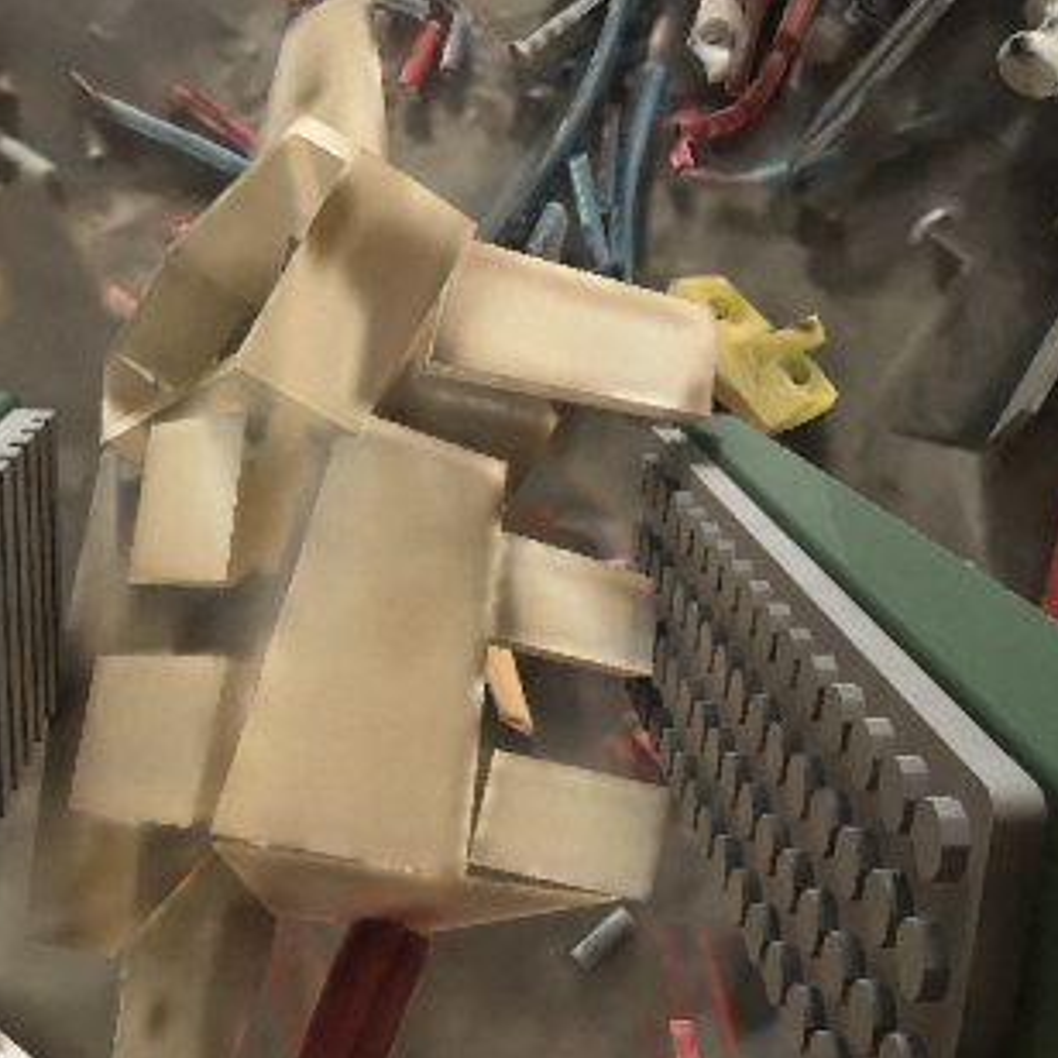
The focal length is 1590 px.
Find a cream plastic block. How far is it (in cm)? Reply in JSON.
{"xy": [314, 328], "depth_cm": 9.8}
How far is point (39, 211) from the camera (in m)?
0.283
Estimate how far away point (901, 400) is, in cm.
27.2
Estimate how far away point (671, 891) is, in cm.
25.6
